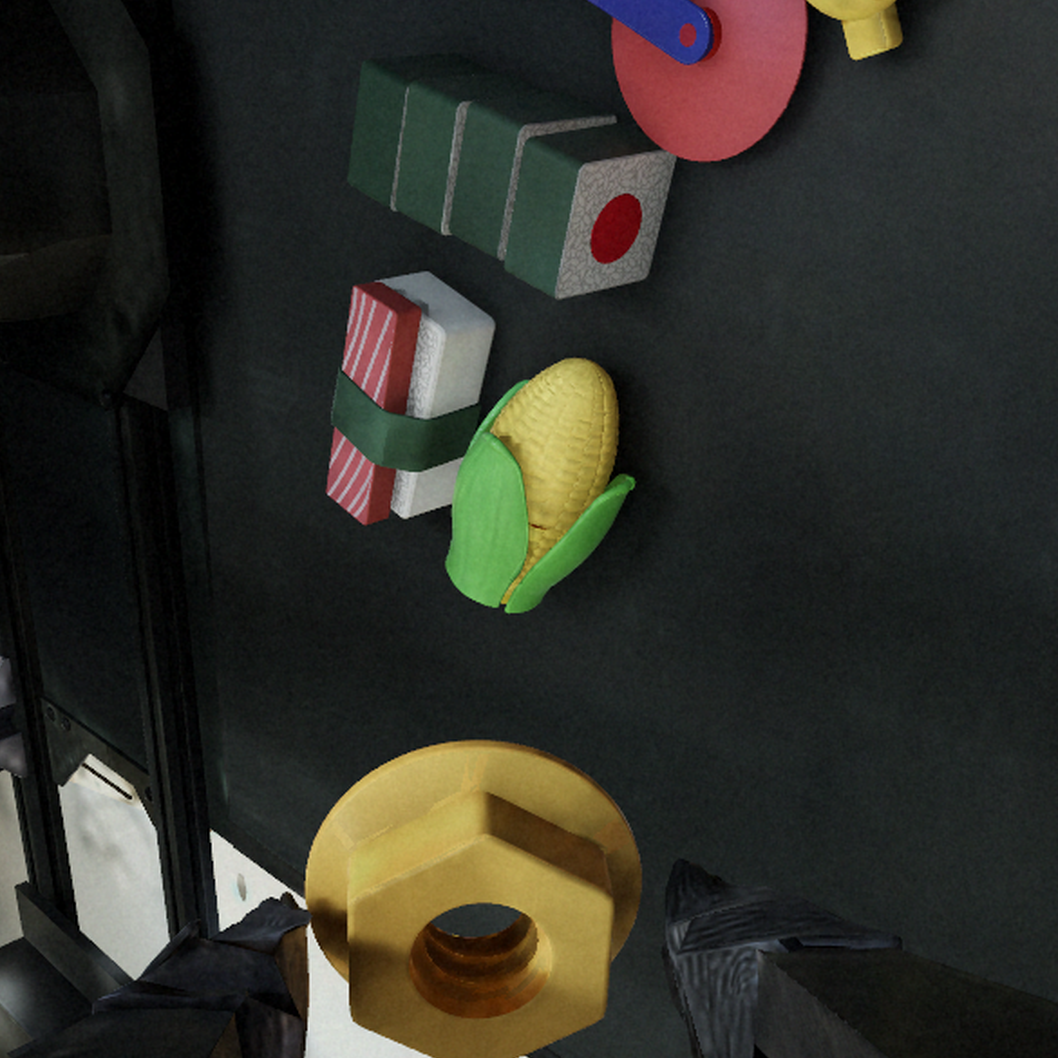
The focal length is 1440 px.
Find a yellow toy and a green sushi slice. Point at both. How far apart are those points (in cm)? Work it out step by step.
Yellow toy: pixel (480, 827), depth ≈ 13.2 cm
Green sushi slice: pixel (603, 207), depth ≈ 36.9 cm
Difference across the image ≈ 13.1 cm
Depth difference = 36.9 - 13.2 = 23.7 cm
Straight-line distance = √(difference across the image² + depth difference²) = √(13.1² + 23.7²) = 27.1 cm
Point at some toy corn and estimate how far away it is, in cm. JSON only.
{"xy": [480, 487], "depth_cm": 41.0}
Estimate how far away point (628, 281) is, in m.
0.393
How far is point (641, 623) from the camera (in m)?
0.441
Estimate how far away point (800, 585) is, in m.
0.391
